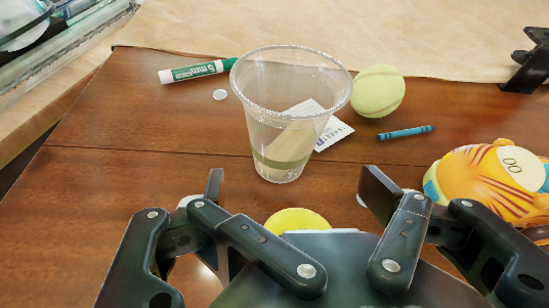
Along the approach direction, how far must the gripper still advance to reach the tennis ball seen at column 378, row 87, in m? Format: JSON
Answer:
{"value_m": 0.143}
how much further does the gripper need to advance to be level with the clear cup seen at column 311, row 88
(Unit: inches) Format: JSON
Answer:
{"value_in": 3.7}
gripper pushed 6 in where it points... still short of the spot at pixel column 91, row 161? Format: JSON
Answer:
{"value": false}
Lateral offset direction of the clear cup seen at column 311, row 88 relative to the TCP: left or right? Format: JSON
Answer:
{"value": "right"}
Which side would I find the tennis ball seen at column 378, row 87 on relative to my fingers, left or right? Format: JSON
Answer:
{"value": "right"}
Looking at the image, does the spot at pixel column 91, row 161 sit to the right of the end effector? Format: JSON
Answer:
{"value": false}
